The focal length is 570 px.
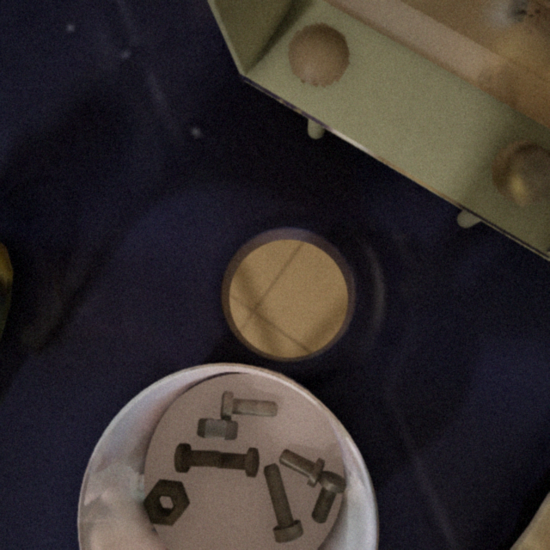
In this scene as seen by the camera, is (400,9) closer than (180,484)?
Yes

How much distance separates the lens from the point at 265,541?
0.156 meters

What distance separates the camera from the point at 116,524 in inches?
5.43

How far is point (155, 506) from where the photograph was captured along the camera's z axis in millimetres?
154

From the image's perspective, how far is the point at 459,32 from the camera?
0.119m

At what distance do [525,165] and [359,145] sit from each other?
1.35 inches

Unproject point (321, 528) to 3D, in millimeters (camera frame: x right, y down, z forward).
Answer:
(13, 70, 156)

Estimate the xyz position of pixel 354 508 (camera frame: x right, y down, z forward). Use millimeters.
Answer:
(20, 58, 141)

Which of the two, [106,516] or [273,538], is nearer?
[106,516]

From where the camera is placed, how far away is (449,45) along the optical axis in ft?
0.396

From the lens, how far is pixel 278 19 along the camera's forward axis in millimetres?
122

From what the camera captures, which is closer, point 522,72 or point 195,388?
point 522,72

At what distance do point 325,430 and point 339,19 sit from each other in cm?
10.6

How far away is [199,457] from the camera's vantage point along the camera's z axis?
0.153m

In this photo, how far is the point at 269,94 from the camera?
0.405 feet

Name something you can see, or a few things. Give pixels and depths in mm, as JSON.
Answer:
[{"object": "loose screw", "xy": [264, 407], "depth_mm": 156}]

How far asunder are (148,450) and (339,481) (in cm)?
5.4
